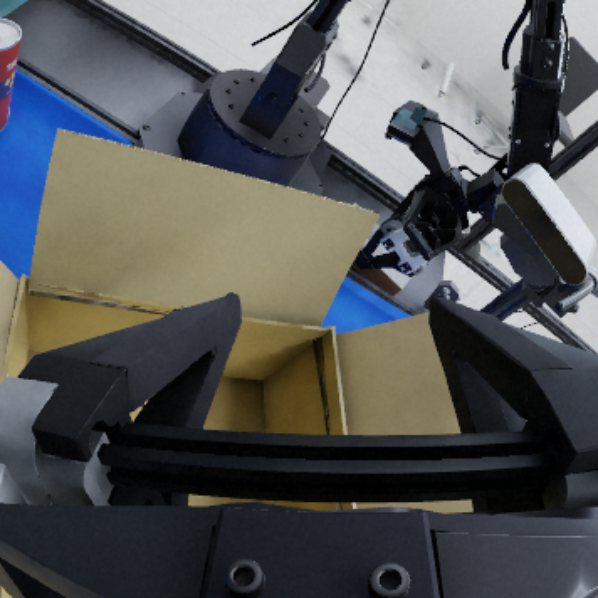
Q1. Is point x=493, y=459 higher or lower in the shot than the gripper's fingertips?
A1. In the shot, point x=493, y=459 appears lower than the gripper's fingertips.

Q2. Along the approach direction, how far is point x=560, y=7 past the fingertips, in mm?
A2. 238 mm more.

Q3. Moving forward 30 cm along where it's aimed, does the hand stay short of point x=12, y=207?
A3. Nope

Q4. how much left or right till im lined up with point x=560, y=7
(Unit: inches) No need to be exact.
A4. Around 7 in right.

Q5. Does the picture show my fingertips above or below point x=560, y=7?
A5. In the picture, the fingertips are below point x=560, y=7.

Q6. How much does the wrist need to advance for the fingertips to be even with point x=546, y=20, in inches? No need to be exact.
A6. About 10 in, forward only.

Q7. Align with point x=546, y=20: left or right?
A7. That's right.

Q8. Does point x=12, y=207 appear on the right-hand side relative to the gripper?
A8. Nope

